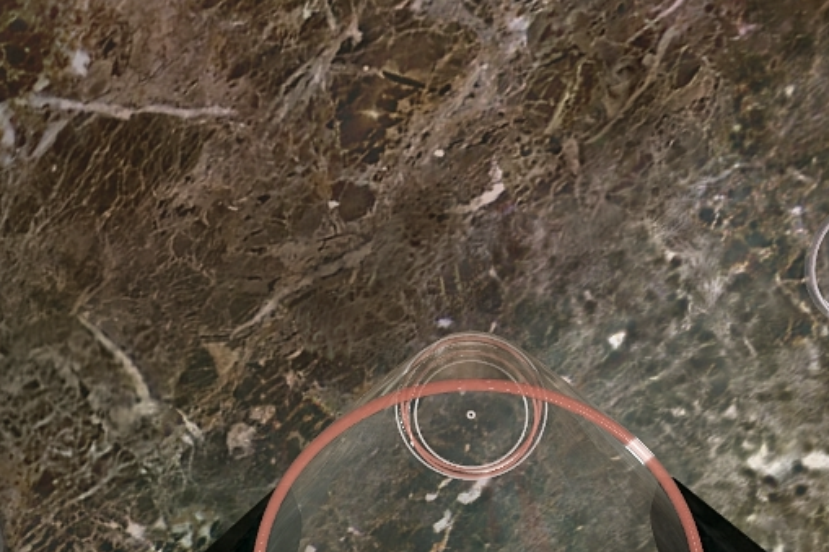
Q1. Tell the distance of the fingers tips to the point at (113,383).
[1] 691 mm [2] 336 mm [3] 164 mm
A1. [3]

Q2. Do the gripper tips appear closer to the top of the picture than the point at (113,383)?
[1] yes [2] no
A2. [2]

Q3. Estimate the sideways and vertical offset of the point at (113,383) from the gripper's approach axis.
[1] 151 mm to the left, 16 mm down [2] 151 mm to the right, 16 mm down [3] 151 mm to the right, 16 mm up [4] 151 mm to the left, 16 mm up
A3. [1]

